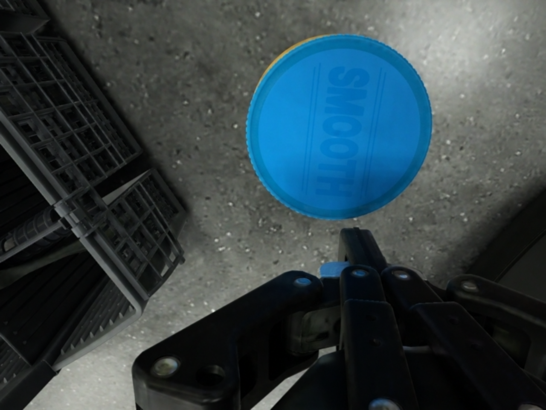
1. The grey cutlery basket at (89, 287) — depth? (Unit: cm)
27.7 centimetres.
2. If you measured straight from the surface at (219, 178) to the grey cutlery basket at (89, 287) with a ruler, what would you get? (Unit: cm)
They're about 11.8 centimetres apart.
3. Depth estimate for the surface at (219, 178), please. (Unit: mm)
297 millimetres.
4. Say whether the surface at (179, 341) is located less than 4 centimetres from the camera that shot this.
no
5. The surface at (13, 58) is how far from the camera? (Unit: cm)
Roughly 19.6 centimetres.
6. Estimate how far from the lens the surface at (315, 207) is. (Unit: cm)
Looks like 16.5 centimetres.
